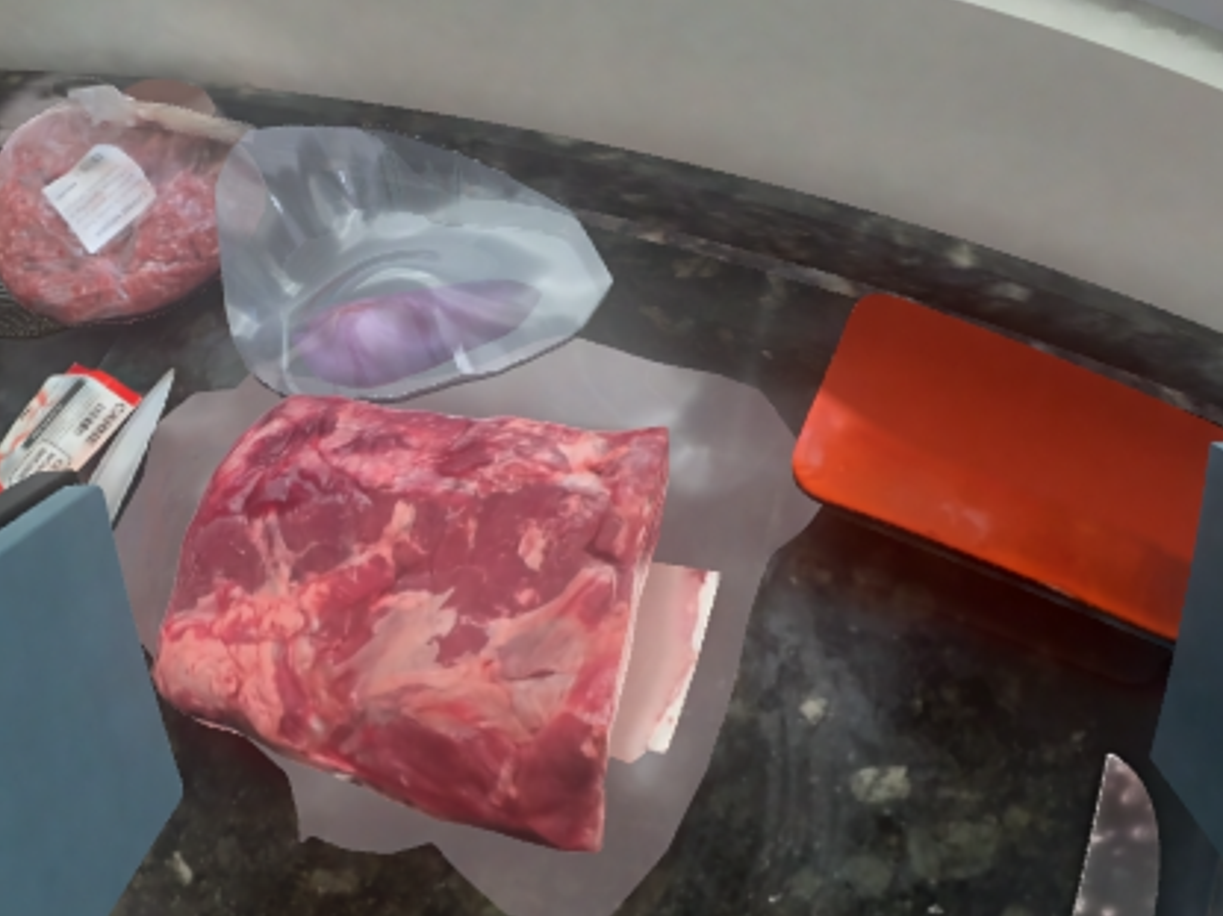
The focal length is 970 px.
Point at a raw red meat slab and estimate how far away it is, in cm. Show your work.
Location: (369, 566)
Endpoints: (370, 791), (440, 412)
Apparent span = sqrt((440 - 370)^2 + (791 - 412)^2) = 385 px
True span ≈ 19.6 cm
Depth = focal length * true span / apparent span = 970 * 19.6 / 385 = 49.4 cm
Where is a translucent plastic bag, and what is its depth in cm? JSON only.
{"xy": [490, 269], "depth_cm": 57.1}
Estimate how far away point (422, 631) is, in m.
0.449
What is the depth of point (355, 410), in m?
0.511
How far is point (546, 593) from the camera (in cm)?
44.8
